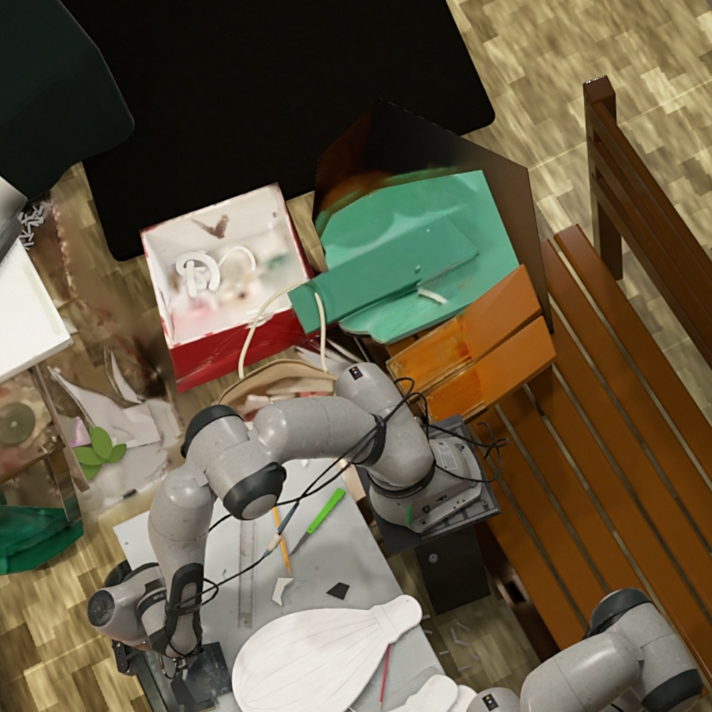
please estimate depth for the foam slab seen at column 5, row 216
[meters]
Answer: 4.41 m
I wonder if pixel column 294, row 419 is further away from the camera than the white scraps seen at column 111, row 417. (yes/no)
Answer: no
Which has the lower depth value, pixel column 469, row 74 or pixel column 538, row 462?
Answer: pixel column 538, row 462
